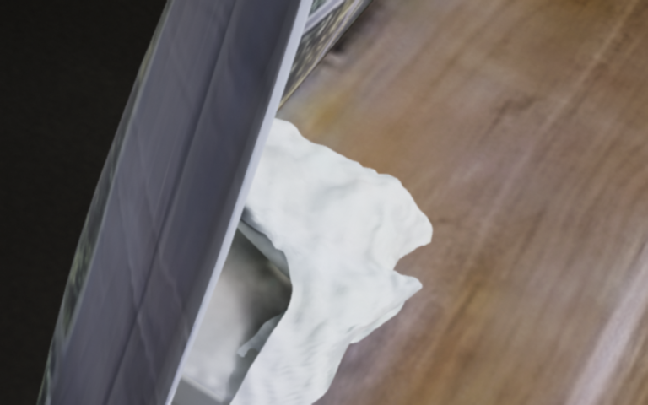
The camera is separated from point (85, 104) by 204 cm.
Comparing point (31, 71) with point (423, 301), the nearer to the camera is point (423, 301).
Along the camera's viewing axis, the white tissue seen at (341, 205) is 67 cm out.
The vector from the white tissue seen at (341, 205) to point (423, 301) has a length of 10 cm.
Of the two, point (106, 82) and point (403, 117), the one nearest the camera is point (403, 117).
Point (349, 40) lies at roughly 86 cm from the camera.
Point (401, 340) is at a depth of 74 cm.
